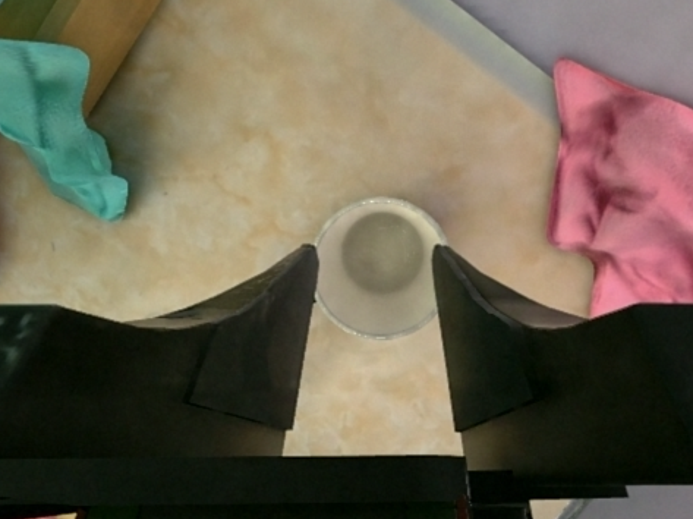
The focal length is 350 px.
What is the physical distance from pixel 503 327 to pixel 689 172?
0.269 m

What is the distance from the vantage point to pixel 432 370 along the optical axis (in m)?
0.323

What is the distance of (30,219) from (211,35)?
0.227 metres

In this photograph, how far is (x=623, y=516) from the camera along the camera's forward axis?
34.1 cm

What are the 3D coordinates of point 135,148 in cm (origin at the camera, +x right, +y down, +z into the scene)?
(-17.8, -9.6, 32.8)

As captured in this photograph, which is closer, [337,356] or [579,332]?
[579,332]

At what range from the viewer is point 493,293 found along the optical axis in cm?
8.7

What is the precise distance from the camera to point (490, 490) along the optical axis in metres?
0.067

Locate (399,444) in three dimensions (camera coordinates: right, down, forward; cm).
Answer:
(5.4, 17.5, 33.6)

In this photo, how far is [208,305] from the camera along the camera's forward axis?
3.39 inches

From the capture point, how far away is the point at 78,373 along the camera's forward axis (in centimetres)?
4.2

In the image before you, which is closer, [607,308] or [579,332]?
[579,332]

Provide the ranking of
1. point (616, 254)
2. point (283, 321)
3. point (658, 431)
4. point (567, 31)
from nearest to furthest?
point (658, 431), point (283, 321), point (567, 31), point (616, 254)

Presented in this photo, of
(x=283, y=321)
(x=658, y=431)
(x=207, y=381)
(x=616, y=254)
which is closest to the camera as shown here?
(x=658, y=431)

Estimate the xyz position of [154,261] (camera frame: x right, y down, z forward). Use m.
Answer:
(-0.166, 0.001, 0.340)

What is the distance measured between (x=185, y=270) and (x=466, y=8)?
34.1cm

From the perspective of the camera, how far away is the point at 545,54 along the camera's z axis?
0.272 meters

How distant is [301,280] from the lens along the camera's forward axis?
125mm

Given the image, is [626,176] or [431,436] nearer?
[626,176]

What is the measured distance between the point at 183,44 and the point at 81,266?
8.42 inches

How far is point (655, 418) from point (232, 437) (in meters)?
0.076

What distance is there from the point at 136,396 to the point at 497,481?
0.064 metres

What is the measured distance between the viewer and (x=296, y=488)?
2.7 centimetres
